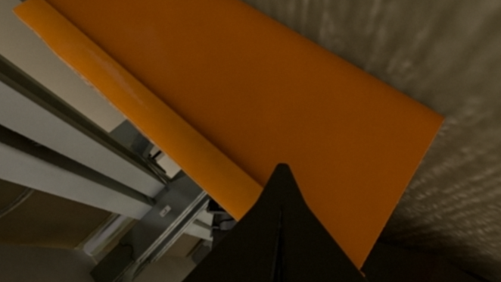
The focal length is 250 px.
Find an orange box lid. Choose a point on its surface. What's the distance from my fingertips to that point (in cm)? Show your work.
Where the fingertips would meet: at (282, 175), depth ≈ 10.9 cm
Orange box lid: at (81, 49), depth ≈ 22.7 cm
Ahead = object depth - fingertip depth = 22.7 - 10.9 = 11.8 cm
Right of the fingertips ≈ -18.4 cm
Down from the fingertips ≈ -8.8 cm
Distance = √(ahead² + right² + down²) = √(11.8² + (-18.4)² + (-8.8)²) = 23.6 cm
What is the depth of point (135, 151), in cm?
131.8
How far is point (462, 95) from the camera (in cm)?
17.5
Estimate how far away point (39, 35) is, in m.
0.238
